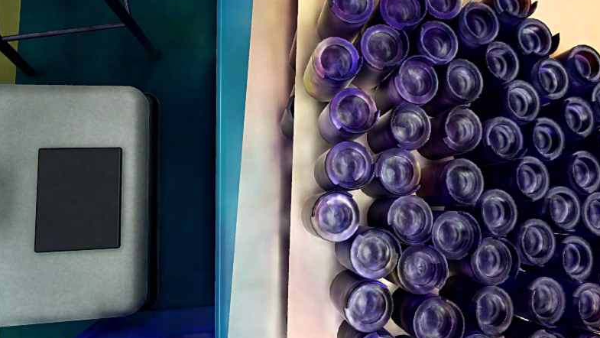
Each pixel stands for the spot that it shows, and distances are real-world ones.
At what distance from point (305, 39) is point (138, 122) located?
0.67 metres

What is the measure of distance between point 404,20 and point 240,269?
0.22m

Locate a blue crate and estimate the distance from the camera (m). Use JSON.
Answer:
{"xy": [107, 334], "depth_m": 0.831}

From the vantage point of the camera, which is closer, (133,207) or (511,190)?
(511,190)

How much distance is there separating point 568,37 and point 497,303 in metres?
0.23

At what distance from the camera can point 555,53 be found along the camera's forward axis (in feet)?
1.05

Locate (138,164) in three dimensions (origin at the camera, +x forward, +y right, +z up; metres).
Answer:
(0.867, -0.330, 0.009)

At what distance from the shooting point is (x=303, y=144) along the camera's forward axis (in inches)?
11.34

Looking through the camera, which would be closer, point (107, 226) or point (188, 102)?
point (107, 226)

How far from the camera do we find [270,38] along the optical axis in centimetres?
35.3

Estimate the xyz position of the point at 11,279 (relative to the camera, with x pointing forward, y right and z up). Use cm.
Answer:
(80.6, -53.5, -20.4)

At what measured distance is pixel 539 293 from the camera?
0.26 m

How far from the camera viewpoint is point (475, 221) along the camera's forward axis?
24.6 centimetres

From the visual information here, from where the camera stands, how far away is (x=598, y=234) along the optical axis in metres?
0.26

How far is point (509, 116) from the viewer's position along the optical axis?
0.26 m

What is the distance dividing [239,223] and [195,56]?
85.1 cm

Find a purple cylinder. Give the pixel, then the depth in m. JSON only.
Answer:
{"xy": [396, 86], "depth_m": 0.254}

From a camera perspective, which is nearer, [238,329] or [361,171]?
[361,171]

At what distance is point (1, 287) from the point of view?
80.3 centimetres
